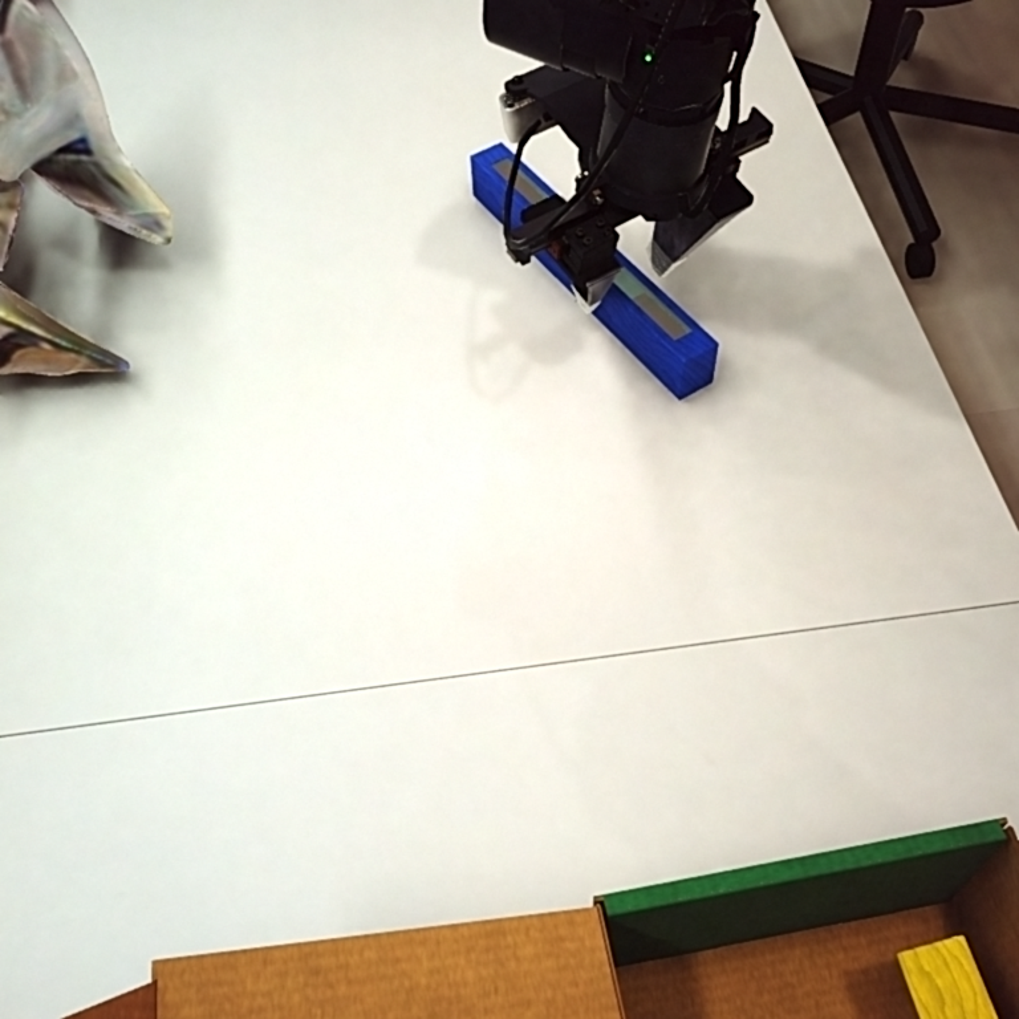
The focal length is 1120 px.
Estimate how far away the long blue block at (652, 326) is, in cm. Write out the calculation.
True size ≈ 4.2 cm
Opposite edges: (630, 352), (675, 303)
Size in the image = √((675 - 630)² + (352 - 303)²) = 67 px
Distance from the camera = focal length × true size / size in the image = 1120 × 4.2 / 67 = 70.2 cm
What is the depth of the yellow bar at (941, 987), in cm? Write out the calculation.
True size ≈ 2.6 cm
Opposite edges: (913, 998), (979, 973)
Size in the image = √((979 - 913)² + (998 - 973)²) = 71 px
Distance from the camera = focal length × true size / size in the image = 1120 × 2.6 / 71 = 41.0 cm
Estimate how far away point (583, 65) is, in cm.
52.4
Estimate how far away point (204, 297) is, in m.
0.732
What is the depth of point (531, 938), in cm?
40.5
